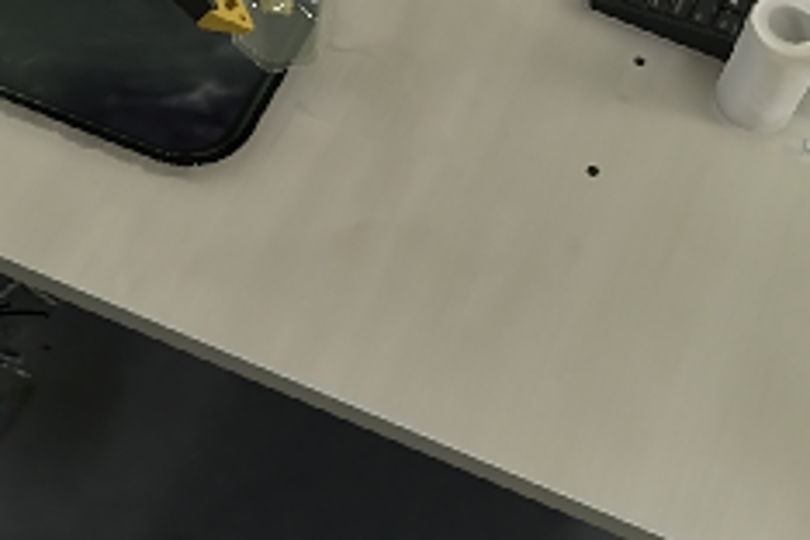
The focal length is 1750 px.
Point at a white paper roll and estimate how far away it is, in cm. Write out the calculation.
Pixel: (794, 43)
Edge pixels: (741, 31), (808, 86)
Apparent size = sqrt((808 - 741)^2 + (86 - 31)^2) = 87 px
True size ≈ 7.1 cm
Depth = focal length * true size / apparent size = 1750 * 7.1 / 87 = 142.8 cm
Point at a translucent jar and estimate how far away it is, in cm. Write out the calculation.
Pixel: (295, 15)
Edge pixels: (242, 0), (331, 0)
Apparent size = 331 - 242 = 89 px
True size ≈ 6.6 cm
Depth = focal length * true size / apparent size = 1750 * 6.6 / 89 = 129.8 cm
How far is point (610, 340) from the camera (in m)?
1.33
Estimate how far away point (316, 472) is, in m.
2.04
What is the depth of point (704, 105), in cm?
146.9
